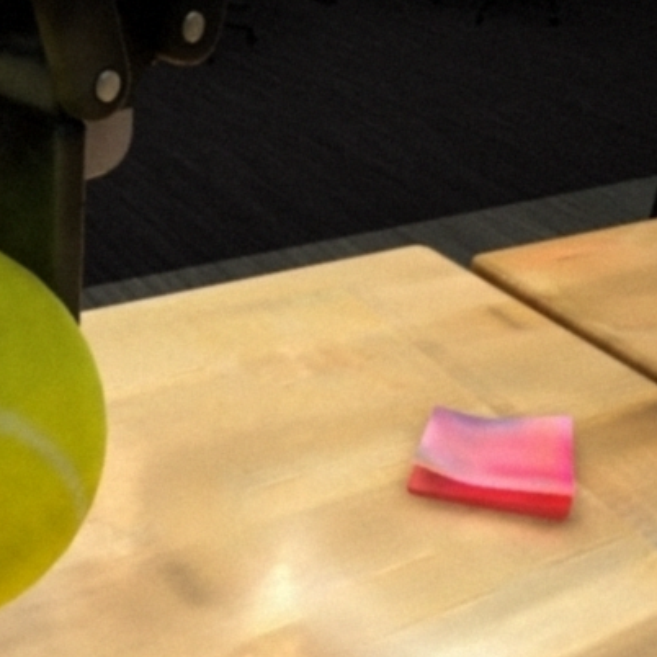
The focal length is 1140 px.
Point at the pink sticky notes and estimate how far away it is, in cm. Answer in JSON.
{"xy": [464, 445], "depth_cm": 47.7}
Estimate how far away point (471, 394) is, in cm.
52.7
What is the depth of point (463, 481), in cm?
44.8
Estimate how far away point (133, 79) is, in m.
0.180
